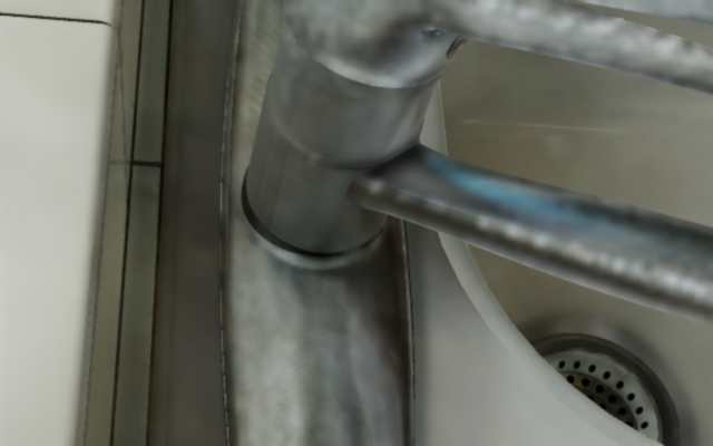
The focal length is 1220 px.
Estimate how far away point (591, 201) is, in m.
0.311
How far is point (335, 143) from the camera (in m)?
0.345
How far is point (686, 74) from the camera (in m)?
0.256
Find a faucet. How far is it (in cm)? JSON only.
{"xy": [280, 337], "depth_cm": 37.4}
